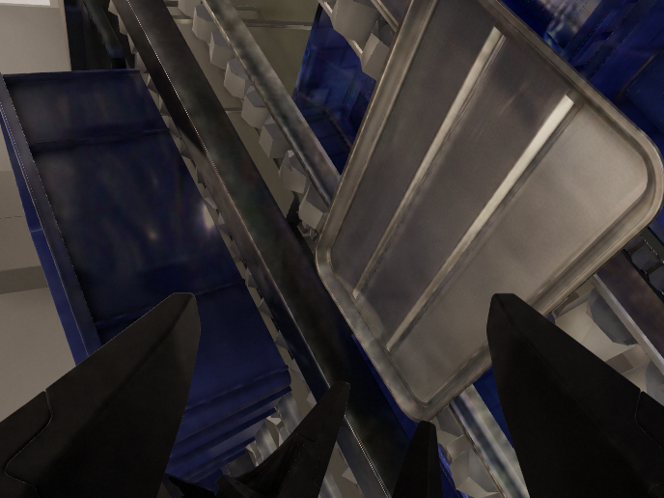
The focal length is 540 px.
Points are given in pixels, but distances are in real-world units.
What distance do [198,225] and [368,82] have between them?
71.1cm

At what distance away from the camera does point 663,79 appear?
693mm

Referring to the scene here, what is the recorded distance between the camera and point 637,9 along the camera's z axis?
598 millimetres

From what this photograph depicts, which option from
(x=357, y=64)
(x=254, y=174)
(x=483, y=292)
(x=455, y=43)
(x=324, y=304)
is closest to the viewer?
(x=455, y=43)

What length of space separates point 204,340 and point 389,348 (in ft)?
0.776

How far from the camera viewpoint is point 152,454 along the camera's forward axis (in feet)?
0.300

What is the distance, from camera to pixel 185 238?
601mm

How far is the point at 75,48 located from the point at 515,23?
93.8cm

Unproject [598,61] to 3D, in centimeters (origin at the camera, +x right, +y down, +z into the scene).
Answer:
(32.4, -22.8, 65.0)

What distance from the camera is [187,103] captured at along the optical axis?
0.558 metres

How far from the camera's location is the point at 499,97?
24.0 cm

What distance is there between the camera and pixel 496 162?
0.252 m

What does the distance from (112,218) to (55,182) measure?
72 millimetres

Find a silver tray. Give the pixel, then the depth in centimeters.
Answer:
(499, 192), 25.6 centimeters

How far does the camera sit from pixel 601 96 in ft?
0.629

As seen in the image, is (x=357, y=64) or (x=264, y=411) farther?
(x=357, y=64)

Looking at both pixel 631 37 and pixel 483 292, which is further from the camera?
pixel 631 37

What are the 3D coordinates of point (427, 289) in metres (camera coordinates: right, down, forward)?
(0.057, 0.024, 0.323)
